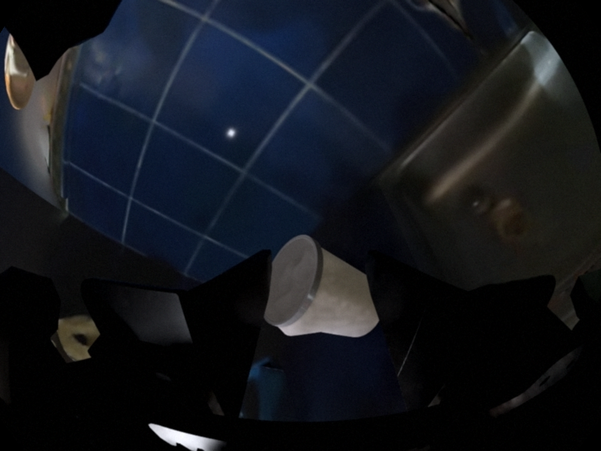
- Depth to point (x=100, y=309), please. (Unit: cm)
- Point (x=100, y=309) sits about 3.9 centimeters away.
- what depth is point (x=400, y=296) at
(Unit: cm)
- It's roughly 7.6 centimeters from the lens.
- Looking at this photo, what's the depth of point (x=224, y=291) (cm)?
- 6.4 centimeters, roughly.
- Is point (x=409, y=356) out past 10 centimeters from the camera?
- No
- Give me the depth of point (x=228, y=274). (Unit: cm)
- Estimated at 7.7 centimeters.
